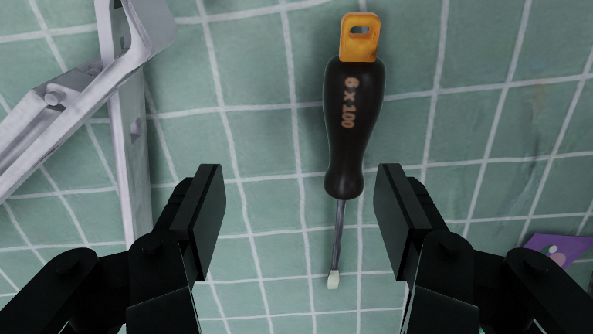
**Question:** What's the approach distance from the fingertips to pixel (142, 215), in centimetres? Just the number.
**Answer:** 5

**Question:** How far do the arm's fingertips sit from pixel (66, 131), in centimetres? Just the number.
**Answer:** 9

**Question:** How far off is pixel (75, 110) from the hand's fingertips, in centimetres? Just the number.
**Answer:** 9

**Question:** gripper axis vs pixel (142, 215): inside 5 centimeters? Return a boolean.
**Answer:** False

